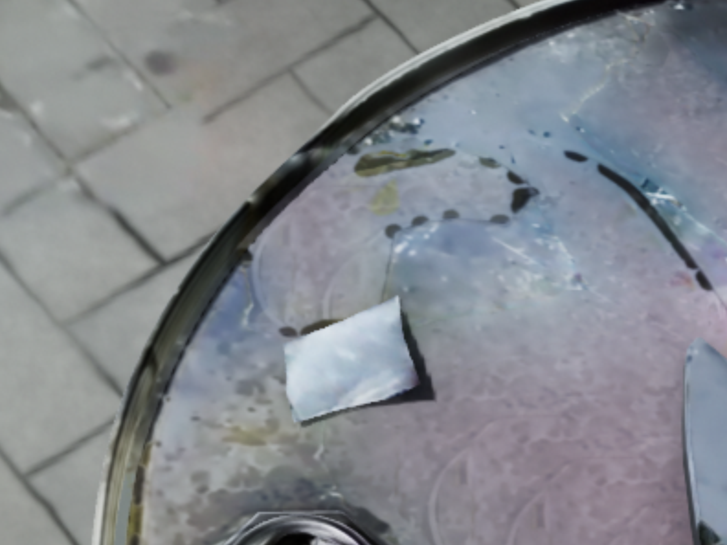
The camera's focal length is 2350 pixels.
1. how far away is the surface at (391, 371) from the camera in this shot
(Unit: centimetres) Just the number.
88.1
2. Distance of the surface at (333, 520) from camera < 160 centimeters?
yes
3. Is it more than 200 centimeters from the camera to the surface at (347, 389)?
no
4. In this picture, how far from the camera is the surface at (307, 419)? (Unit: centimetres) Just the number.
87.9
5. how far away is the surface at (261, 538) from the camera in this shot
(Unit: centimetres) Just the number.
84.1
